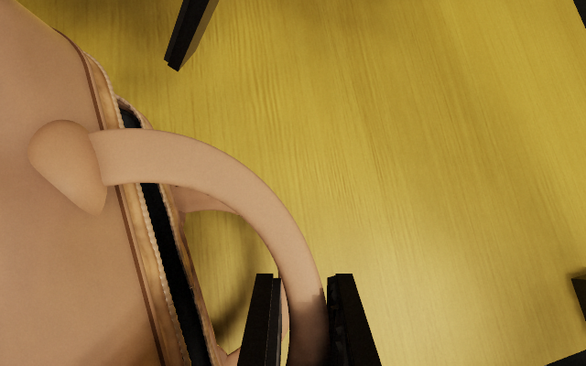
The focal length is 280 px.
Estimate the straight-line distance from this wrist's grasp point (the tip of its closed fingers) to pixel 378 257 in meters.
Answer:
0.20

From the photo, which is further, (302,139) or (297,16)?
(297,16)

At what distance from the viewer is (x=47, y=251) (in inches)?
3.17

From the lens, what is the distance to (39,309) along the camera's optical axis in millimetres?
76

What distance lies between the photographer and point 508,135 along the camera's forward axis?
379mm

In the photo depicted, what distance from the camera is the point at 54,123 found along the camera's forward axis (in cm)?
10.1

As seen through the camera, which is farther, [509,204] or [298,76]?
[509,204]

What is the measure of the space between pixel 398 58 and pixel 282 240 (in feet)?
1.15

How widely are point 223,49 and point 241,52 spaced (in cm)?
1.9

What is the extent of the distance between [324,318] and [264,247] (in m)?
0.17

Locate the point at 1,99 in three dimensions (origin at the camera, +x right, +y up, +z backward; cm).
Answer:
(-9.2, 2.6, -8.8)

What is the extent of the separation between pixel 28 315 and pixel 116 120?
0.09 meters

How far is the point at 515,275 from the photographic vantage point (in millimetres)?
327

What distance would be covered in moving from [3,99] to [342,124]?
28.0 cm

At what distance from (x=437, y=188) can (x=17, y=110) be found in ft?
1.17

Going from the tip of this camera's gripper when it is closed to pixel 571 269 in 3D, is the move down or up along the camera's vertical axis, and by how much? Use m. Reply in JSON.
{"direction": "down", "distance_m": 0.060}

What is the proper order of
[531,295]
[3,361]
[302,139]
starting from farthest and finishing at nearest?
[531,295], [302,139], [3,361]

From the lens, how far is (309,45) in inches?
13.29

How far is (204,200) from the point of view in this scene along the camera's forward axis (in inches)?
8.60

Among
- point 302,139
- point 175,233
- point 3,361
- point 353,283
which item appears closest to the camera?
point 3,361

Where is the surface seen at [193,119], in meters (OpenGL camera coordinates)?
(-0.100, 0.064, -0.282)

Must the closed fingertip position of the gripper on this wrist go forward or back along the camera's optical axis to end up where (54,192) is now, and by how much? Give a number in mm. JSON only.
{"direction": "back", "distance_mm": 22}

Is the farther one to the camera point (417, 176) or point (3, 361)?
point (417, 176)

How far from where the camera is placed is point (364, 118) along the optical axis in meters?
0.33

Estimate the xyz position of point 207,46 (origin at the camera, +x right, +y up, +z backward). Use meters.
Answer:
(-0.094, 0.150, -0.306)

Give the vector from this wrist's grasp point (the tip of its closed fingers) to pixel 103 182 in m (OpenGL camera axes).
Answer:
(-0.075, 0.048, 0.008)

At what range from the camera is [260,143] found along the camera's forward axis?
0.961 feet
